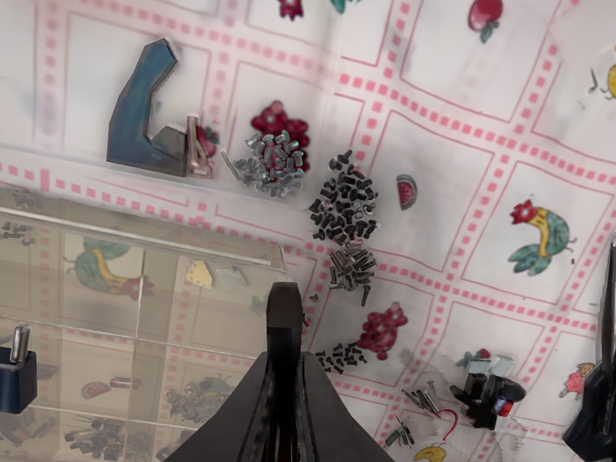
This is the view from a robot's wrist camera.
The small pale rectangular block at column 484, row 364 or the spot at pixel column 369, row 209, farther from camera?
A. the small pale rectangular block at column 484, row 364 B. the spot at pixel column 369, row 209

A

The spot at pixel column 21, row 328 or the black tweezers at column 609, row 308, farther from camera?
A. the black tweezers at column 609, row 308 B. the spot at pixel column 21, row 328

A

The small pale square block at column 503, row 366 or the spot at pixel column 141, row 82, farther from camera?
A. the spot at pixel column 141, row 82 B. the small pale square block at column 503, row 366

B

